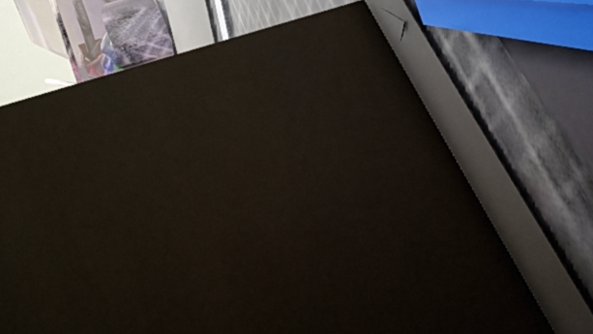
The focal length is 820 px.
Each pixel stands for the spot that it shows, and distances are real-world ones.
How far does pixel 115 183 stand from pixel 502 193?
0.08m

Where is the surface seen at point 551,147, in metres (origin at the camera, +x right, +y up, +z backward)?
(0.044, 0.003, -0.140)

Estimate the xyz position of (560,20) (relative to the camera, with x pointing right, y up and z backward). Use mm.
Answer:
(36, 20, -110)

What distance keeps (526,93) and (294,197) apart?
0.05m

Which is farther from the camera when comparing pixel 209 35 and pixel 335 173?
pixel 209 35

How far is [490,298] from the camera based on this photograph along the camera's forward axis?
0.16 m

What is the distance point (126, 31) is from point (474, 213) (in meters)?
0.45

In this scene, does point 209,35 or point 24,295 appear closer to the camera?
point 24,295

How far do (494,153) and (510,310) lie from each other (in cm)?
3.0

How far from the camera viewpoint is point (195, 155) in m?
0.17

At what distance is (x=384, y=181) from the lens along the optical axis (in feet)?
0.55

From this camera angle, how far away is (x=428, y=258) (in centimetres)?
16.1

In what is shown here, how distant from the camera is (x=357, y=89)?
0.18 metres

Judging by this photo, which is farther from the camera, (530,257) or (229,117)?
(229,117)

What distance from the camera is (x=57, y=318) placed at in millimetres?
152

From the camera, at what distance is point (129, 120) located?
0.17 m

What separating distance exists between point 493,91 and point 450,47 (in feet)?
0.05

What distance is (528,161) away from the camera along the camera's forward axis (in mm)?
150

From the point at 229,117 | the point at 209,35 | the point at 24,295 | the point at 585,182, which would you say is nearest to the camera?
the point at 585,182

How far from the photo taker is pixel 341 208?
0.543ft

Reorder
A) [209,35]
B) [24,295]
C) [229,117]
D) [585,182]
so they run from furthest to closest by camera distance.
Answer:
1. [209,35]
2. [229,117]
3. [24,295]
4. [585,182]

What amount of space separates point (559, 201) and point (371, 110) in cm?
4.9

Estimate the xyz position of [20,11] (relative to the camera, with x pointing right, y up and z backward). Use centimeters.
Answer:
(-25.3, 14.3, -75.2)
